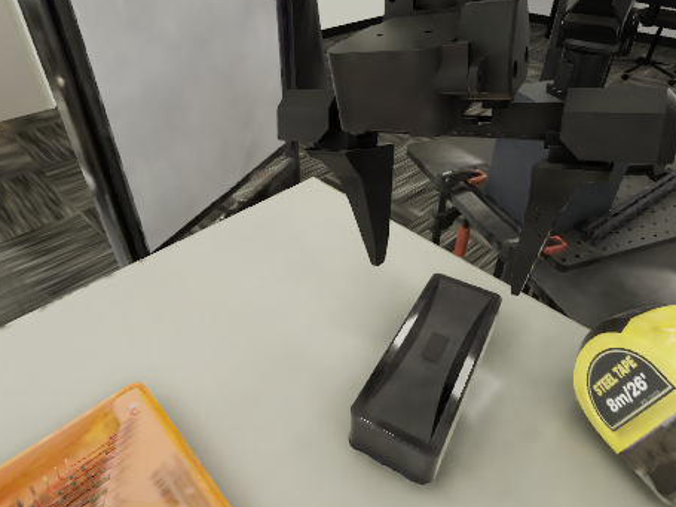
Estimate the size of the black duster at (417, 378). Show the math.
Actual size ≈ 12.4 cm
Endpoints: (383, 465), (457, 279)
Size in the image = √((457 - 383)² + (465 - 279)²) = 200 px
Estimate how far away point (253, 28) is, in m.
1.054
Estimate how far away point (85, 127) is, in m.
0.707
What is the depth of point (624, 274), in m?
0.665
